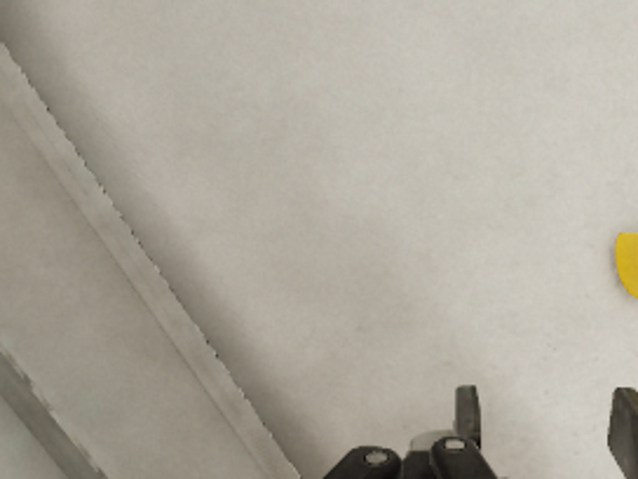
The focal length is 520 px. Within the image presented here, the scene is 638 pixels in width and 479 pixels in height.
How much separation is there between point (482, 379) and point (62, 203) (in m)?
0.26

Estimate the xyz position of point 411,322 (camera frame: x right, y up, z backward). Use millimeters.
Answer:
(56, -50, -292)

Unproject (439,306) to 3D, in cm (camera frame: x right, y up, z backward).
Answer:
(7.1, -3.9, -28.4)

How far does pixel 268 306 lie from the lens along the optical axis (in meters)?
0.32

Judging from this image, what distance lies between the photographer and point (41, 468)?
0.26m

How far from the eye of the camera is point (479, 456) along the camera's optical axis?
0.10 m

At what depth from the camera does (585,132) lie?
245mm

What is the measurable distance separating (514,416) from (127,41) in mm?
295

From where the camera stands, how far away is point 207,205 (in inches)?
12.85

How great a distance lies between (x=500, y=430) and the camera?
0.923 ft

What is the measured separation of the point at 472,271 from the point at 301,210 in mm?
101

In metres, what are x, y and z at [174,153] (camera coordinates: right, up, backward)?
(-0.072, 0.042, -0.328)

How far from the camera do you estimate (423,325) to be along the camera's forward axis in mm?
290

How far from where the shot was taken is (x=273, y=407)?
0.34 metres

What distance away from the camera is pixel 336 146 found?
29.3 centimetres

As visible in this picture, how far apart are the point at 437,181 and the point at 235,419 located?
19.6 centimetres
